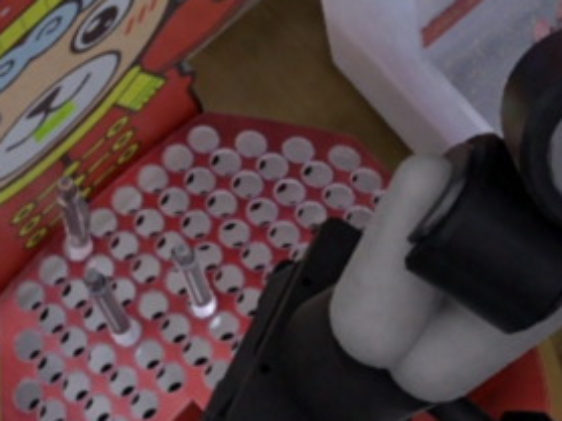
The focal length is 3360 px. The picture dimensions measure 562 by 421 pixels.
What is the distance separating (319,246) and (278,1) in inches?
17.94

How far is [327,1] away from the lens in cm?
160.4

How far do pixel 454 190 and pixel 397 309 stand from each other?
53mm

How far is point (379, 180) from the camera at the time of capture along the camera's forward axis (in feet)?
5.134

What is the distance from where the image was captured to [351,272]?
3.968 ft

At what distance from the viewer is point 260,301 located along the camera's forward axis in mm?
1296

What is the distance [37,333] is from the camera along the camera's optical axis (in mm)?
1521

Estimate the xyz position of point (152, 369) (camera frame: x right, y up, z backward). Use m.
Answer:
(-0.058, -0.071, -1.503)

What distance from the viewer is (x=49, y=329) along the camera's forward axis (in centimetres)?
154.7

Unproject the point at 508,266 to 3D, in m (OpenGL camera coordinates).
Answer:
(0.080, -0.020, -1.175)

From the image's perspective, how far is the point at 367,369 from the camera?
48.18 inches

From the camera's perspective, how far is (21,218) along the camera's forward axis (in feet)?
4.815

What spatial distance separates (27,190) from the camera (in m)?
1.442

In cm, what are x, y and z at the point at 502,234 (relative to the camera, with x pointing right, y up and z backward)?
(7.7, -0.8, -117.2)

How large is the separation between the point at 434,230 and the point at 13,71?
0.212 meters
